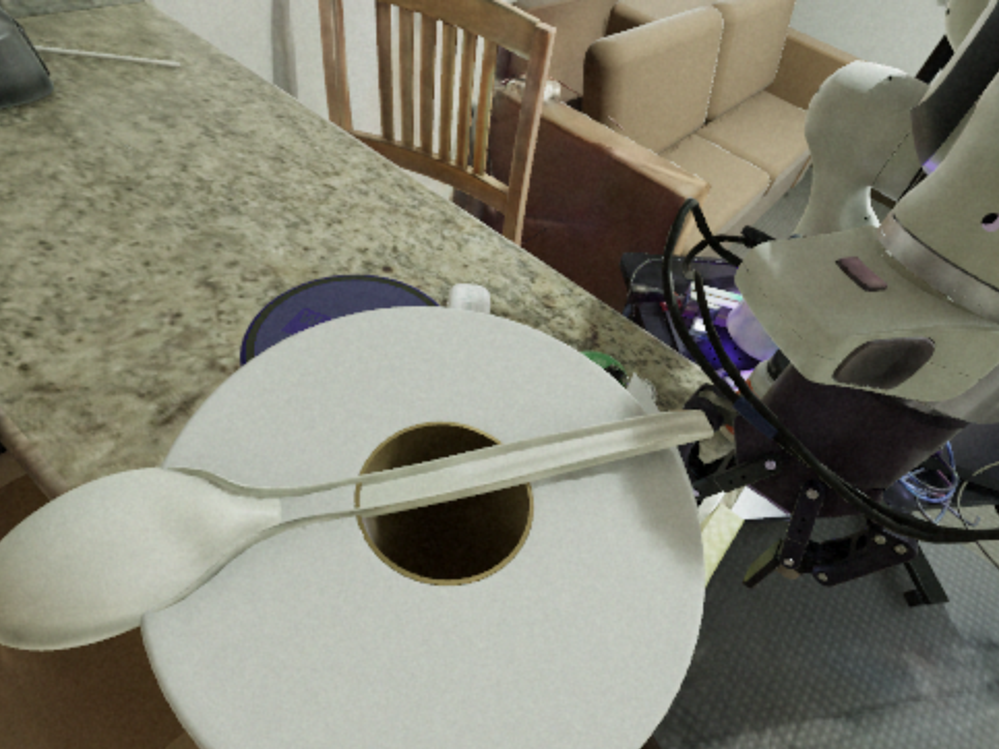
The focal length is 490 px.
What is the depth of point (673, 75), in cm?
163.3
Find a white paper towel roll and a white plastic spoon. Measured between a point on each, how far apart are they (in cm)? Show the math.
White paper towel roll: at (542, 632), depth ~ 10.6 cm
White plastic spoon: at (135, 547), depth ~ 9.5 cm
Gap in the image plane ~ 8.1 cm
Depth gap = 10.6 - 9.5 = 1.1 cm
Straight-line distance = sqrt(gap in the image plane**2 + depth gap**2) = sqrt(8.1**2 + 1.1**2) = 8.2 cm
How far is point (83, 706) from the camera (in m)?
0.372
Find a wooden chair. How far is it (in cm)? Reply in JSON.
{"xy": [495, 13], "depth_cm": 89.5}
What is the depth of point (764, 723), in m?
1.253
